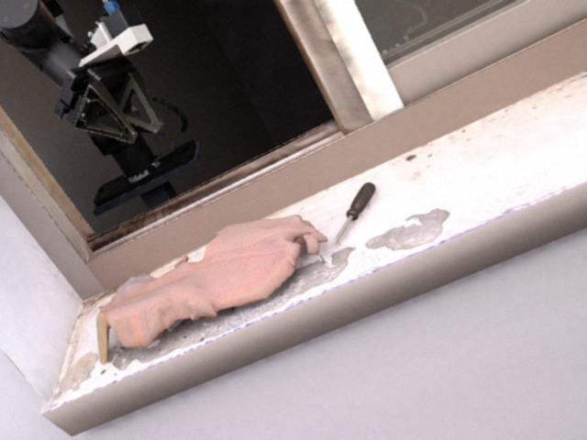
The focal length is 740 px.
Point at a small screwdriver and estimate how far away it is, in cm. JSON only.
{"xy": [358, 204], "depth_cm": 82.0}
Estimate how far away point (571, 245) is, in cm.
74.7
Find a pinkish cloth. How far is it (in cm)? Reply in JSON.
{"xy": [131, 314], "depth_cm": 79.1}
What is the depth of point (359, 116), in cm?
90.5
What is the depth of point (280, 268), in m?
0.773
